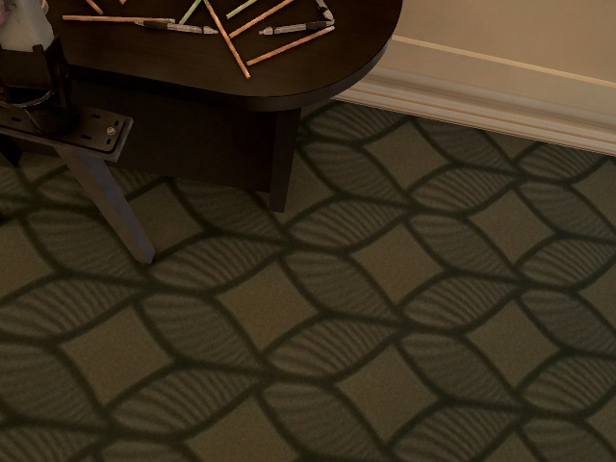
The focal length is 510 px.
How far away from the viewer does the writing instrument at column 151, row 19 sit (cm)?
=> 91
does the camera sit more than 80 centimeters from pixel column 384, row 232
=> Yep
How far away does pixel column 183, row 109 sit from the point where this was shot (cm)?
=> 125
